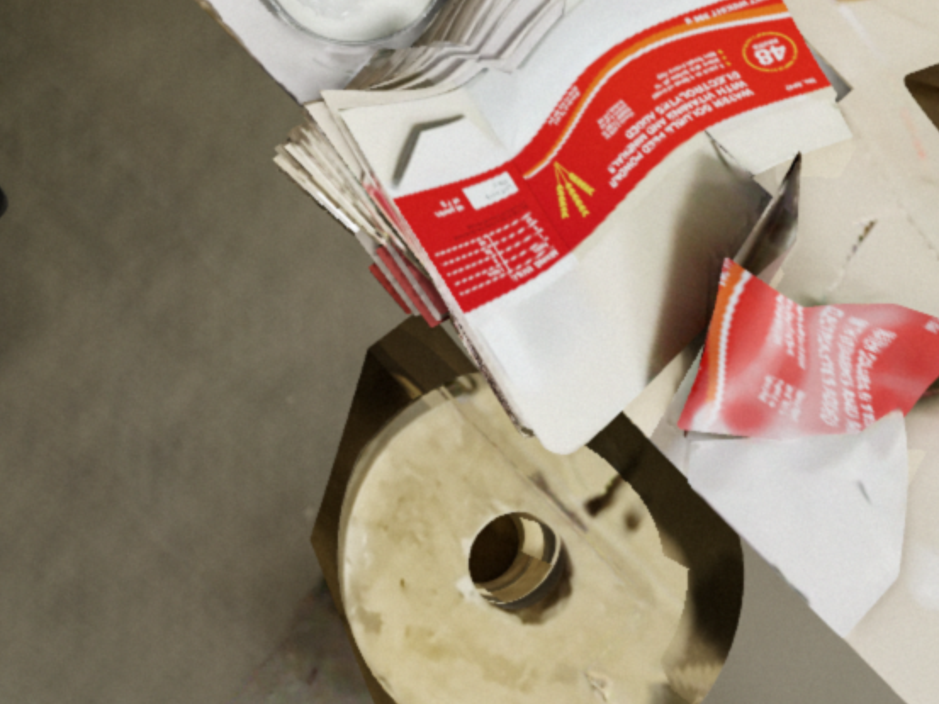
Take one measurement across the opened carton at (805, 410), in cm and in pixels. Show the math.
Actual size ≈ 19.3 cm
Edge pixels: (711, 506), (907, 307)
Size in pixels = √((907 − 711)² + (506 − 307)²) = 279 px
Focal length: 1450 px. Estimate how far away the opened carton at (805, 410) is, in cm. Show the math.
Depth = focal length × actual size ÷ size in pixels = 1450 × 19.3 ÷ 279 = 100.3 cm
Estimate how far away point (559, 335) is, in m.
0.988
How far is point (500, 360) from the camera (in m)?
0.973
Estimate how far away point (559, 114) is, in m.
1.021
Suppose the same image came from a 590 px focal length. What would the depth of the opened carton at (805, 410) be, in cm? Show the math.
Depth = focal length × actual size ÷ size in pixels = 590 × 19.3 ÷ 279 = 40.8 cm
